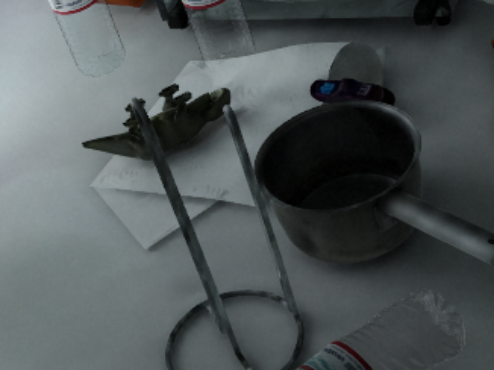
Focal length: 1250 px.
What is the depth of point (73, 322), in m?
1.19
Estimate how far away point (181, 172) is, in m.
1.31
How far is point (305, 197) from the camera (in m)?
1.22
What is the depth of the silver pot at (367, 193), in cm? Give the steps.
Actual size: about 14.4 cm
Edges: (383, 254), (386, 103)
Size in pixels = sqrt((386 - 383)^2 + (254 - 103)^2) = 151 px
Distance = focal length * actual size / size in pixels = 1250 * 14.4 / 151 = 119.2 cm
